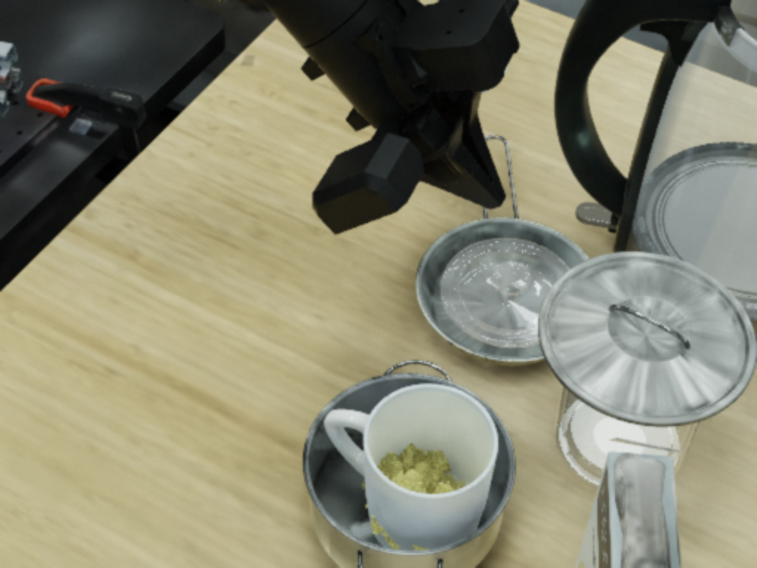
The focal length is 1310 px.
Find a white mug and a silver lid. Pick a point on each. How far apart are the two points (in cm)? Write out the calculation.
White mug: pixel (408, 511), depth ~ 70.3 cm
Silver lid: pixel (651, 373), depth ~ 71.0 cm
Difference in the image plane ~ 15.0 cm
Depth difference = 71.0 - 70.3 = 0.7 cm
Total distance = sqrt(difference in the image plane**2 + depth difference**2) = sqrt(15.0**2 + 0.7**2) = 15.0 cm
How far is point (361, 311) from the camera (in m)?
0.875
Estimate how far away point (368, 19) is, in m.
0.730
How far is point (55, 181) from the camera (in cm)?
104.8
